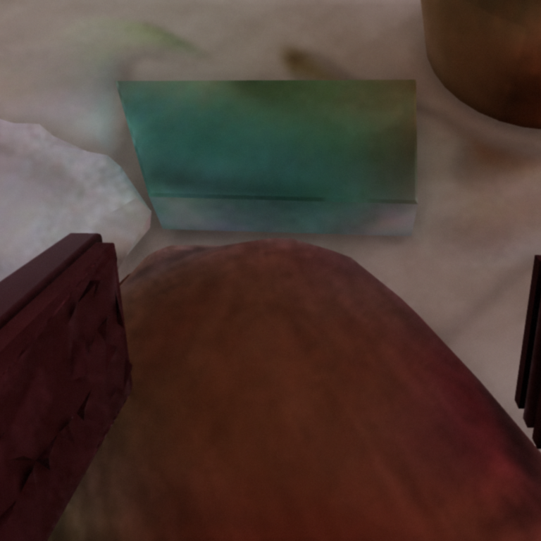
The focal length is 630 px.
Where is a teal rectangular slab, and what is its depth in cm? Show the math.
Position in the image: (325, 141)
Opposite edges: (137, 157), (416, 157)
Apparent size = 416 - 137 = 279 px
Physical size: about 8.1 cm
Depth = focal length * physical size / apparent size = 630 * 8.1 / 279 = 18.3 cm
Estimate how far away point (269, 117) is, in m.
0.189
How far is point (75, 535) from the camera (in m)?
0.103
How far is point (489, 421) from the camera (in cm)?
11.2
